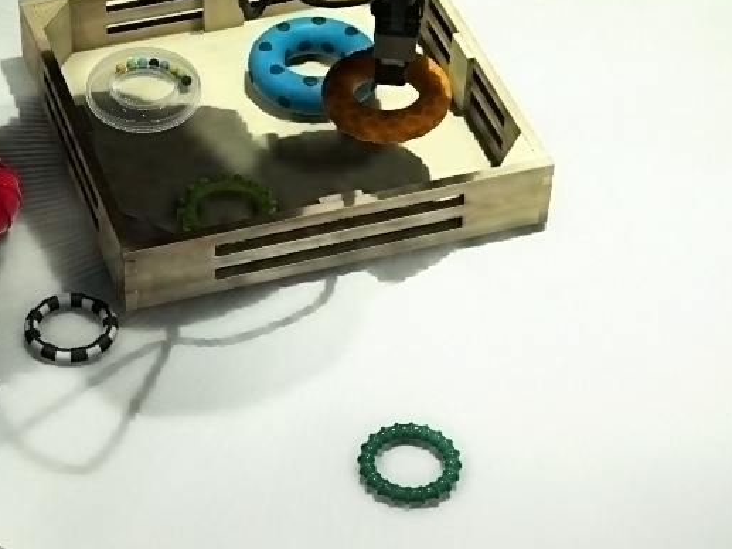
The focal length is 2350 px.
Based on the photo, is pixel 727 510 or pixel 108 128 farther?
pixel 108 128

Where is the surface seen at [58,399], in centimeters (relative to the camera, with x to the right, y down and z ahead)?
(-19.4, 7.9, 147.6)

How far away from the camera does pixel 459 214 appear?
158.2 cm

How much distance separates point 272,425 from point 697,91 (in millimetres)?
461

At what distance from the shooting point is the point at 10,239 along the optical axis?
62.29 inches

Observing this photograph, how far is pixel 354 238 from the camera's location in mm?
1563

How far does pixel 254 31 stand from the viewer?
5.764ft

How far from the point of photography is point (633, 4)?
1806 millimetres

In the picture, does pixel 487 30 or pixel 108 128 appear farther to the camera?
pixel 487 30

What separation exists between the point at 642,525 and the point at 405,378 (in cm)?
18.4

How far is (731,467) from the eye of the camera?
146.1 cm

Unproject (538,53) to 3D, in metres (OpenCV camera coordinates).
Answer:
(0.129, -0.165, 1.757)

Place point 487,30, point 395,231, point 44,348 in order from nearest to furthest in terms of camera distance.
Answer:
point 44,348, point 395,231, point 487,30

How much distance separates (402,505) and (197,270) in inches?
8.76

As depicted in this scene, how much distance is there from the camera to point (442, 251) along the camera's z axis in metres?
1.59

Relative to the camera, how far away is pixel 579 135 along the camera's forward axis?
1.69 metres

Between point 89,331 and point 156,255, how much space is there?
68 mm
